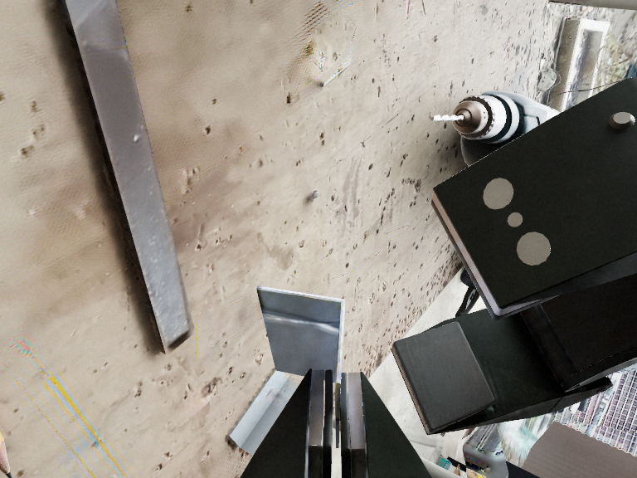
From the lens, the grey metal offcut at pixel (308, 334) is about 5.5 inches away.
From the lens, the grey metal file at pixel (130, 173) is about 8.4 inches away.
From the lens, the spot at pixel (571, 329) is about 6.9 inches away.
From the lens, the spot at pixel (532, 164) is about 4.3 inches away.
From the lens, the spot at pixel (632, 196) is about 3.9 inches away.
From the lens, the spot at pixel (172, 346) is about 10.2 inches away.
